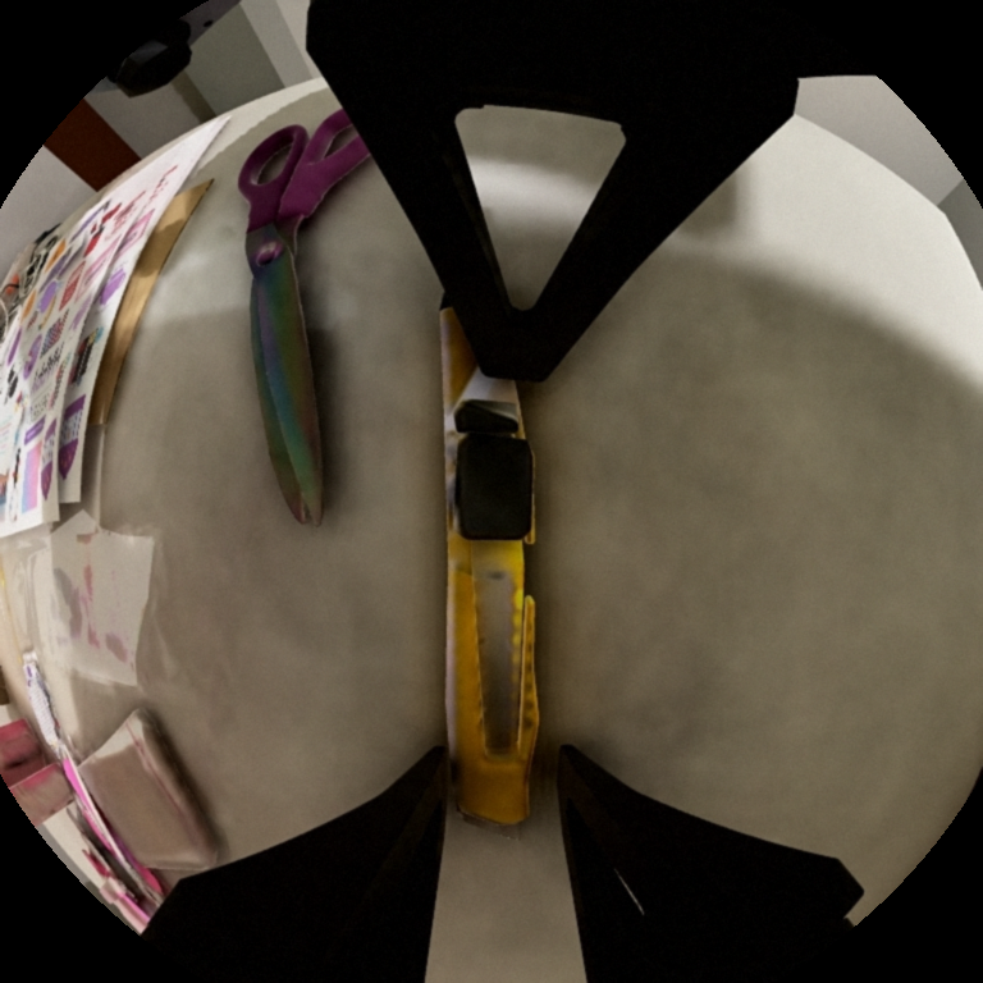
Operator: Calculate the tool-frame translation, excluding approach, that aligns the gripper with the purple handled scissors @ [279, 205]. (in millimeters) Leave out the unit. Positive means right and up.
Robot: [-85, 181]
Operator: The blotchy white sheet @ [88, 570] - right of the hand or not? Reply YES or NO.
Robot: NO
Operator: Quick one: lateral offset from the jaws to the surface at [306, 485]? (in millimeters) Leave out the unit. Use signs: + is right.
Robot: -51
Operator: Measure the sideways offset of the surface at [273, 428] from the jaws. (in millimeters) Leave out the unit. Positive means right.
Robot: -65
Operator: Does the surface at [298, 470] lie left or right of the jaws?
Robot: left
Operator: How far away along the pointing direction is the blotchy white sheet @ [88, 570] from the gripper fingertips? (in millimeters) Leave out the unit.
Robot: 20
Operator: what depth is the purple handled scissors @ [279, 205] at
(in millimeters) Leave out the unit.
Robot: 108
